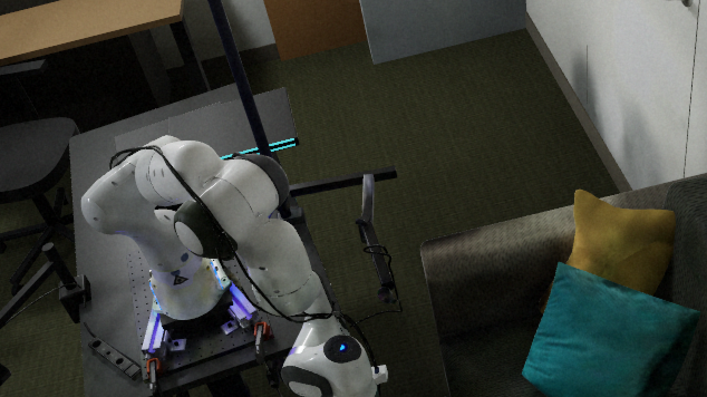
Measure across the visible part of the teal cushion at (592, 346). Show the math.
Actual size ≈ 30.6 cm
Edges: (538, 327), (676, 376)
Size in pixels = √((676 - 538)² + (376 - 327)²) = 146 px
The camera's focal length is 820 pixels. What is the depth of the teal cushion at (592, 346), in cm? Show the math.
Distance from the camera = focal length · actual size / size in pixels = 820 · 30.6 / 146 = 171.9 cm
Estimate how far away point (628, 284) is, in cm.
191.4
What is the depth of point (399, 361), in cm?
265.8
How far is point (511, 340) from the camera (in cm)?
206.7
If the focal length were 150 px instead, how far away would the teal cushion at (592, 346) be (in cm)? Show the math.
Distance from the camera = focal length · actual size / size in pixels = 150 · 30.6 / 146 = 31.4 cm
